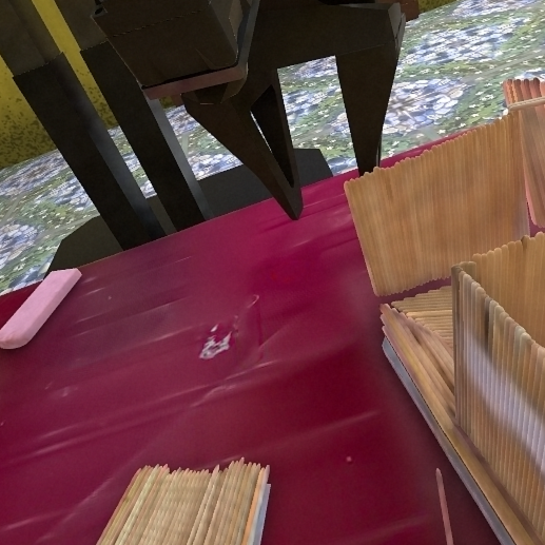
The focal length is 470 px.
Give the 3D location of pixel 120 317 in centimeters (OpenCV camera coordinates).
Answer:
(-8.8, 2.6, 27.7)

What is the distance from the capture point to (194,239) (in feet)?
1.05

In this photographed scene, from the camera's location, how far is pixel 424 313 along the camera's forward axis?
191 millimetres

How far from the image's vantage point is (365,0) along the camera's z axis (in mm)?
185

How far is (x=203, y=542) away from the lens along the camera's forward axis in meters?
0.15

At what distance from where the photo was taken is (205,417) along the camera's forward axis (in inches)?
7.83

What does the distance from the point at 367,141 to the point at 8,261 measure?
70.60 inches

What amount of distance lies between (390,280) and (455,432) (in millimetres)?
72

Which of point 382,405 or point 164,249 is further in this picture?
point 164,249

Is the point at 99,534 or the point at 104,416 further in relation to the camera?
the point at 104,416

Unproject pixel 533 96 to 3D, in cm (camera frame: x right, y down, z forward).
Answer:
(10.0, -6.7, 17.7)

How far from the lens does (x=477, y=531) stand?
0.436ft

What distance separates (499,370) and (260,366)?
12.1cm

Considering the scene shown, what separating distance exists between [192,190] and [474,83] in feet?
4.24

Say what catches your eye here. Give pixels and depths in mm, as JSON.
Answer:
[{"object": "pink rectangular block", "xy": [39, 313], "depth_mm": 296}]

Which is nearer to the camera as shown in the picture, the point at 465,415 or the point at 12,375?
the point at 465,415

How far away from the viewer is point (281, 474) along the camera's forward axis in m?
0.17

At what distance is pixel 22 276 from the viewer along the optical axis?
5.143ft
